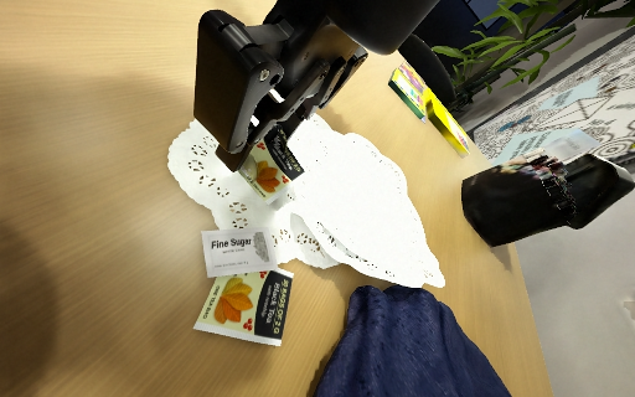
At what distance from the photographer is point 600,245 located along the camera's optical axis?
53.9cm

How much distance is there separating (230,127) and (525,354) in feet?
1.918

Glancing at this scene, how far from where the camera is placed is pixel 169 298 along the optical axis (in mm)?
145

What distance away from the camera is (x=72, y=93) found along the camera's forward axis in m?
0.167

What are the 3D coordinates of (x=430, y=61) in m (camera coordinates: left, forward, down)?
(-0.593, 1.146, -0.716)

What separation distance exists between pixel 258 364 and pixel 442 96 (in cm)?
143.9

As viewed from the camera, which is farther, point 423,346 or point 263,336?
point 423,346

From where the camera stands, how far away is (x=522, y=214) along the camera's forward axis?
0.454 metres

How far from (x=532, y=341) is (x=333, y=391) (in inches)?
20.46

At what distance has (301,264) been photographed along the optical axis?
21.3 cm

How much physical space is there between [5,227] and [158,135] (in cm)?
10.4

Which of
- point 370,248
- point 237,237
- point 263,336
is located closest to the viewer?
point 263,336

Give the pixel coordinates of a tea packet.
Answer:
[268,166]

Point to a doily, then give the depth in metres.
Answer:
(386,247), 0.278 metres

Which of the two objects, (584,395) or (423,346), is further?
(584,395)

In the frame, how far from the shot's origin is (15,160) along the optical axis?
133mm

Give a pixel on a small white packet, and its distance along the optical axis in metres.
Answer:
(241,259), 0.177 metres

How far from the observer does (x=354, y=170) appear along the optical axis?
328mm

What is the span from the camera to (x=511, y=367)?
1.123 feet

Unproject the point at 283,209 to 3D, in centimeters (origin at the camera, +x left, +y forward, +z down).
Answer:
(3.5, 22.8, 1.1)
